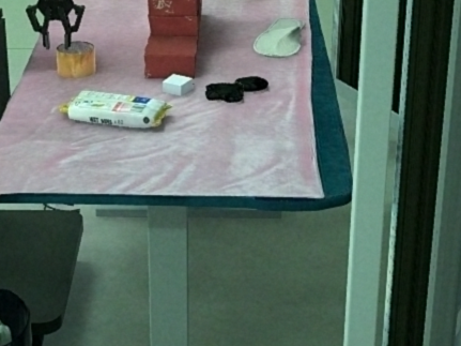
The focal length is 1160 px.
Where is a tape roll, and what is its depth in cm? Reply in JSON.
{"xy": [74, 65], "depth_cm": 263.9}
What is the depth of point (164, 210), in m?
2.289
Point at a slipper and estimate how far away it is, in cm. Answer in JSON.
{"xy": [281, 46], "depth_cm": 277.0}
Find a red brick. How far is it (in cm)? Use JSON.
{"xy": [172, 0], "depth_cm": 269.4}
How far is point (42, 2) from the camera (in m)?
2.617
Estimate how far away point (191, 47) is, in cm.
266.1
